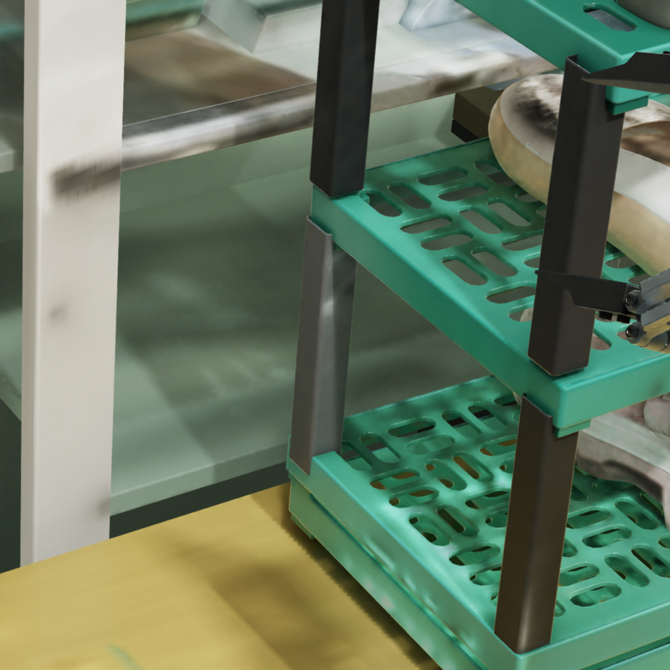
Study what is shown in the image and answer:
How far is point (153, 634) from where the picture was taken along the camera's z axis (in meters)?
1.505

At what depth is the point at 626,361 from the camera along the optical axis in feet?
4.332

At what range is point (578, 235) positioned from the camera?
1.252m

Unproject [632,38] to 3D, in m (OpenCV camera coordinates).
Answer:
(0.144, -0.143, 1.215)

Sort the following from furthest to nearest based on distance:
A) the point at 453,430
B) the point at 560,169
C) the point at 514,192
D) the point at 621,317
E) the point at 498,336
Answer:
the point at 453,430, the point at 514,192, the point at 498,336, the point at 560,169, the point at 621,317

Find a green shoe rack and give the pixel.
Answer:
(544, 479)

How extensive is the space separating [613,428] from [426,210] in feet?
0.631

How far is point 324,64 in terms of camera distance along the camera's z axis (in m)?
1.411

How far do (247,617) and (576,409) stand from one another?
311 mm

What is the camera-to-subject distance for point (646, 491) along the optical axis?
4.962 ft

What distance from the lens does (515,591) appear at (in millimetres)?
1377

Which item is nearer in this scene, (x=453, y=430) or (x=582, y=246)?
(x=582, y=246)

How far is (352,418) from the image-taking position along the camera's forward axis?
1.577 meters

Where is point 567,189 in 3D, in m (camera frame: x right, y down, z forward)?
(0.115, -0.072, 1.245)

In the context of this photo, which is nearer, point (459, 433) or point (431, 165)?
point (431, 165)

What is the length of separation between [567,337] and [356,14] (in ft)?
0.756

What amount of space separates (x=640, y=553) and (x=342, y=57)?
1.230ft

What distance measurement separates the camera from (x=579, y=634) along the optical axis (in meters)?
1.412
